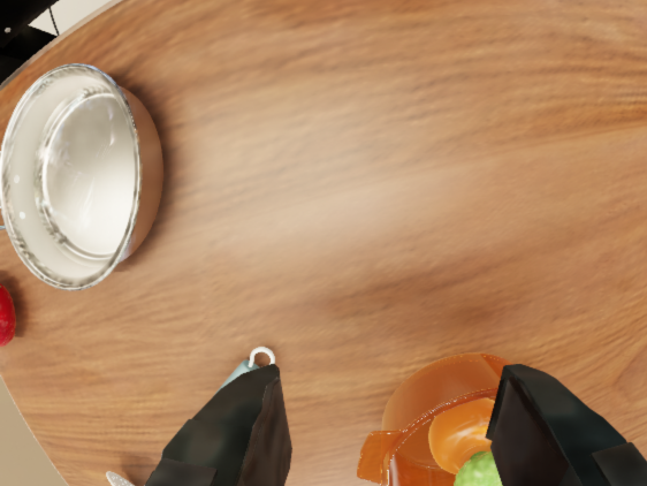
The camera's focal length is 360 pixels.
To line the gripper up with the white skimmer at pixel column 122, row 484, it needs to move 17 centimeters left.
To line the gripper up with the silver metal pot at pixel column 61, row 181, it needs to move 16 centimeters left.
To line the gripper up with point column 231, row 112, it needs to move 6 centimeters left.
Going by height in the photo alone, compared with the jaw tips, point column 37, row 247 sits higher.
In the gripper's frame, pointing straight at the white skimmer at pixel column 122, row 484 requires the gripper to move down.
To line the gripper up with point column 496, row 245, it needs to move 5 centimeters right.
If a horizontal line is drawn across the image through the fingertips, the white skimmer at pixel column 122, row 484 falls below it.
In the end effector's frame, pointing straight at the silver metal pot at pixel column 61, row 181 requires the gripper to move up.
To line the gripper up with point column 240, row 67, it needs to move 6 centimeters left.
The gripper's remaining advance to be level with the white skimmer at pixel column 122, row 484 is 4 centimeters.
